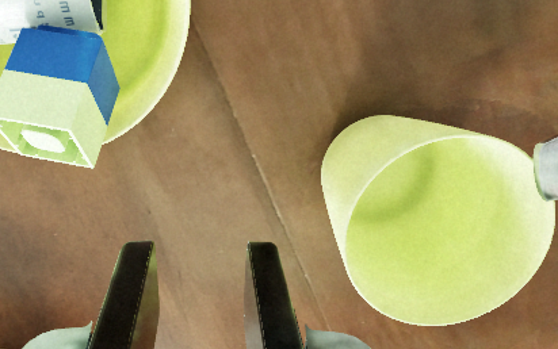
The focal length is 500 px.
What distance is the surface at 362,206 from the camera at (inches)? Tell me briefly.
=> The range from the camera to the surface at 362,206 is 10.7in.
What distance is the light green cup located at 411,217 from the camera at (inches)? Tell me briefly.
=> The range from the camera to the light green cup located at 411,217 is 10.5in.
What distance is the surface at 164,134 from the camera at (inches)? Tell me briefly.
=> The range from the camera to the surface at 164,134 is 9.7in.
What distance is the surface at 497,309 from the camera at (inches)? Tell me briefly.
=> The range from the camera to the surface at 497,309 is 12.0in.
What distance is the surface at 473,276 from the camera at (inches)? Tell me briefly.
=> The range from the camera to the surface at 473,276 is 8.5in.
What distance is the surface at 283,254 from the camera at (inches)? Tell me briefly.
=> The range from the camera to the surface at 283,254 is 10.9in.
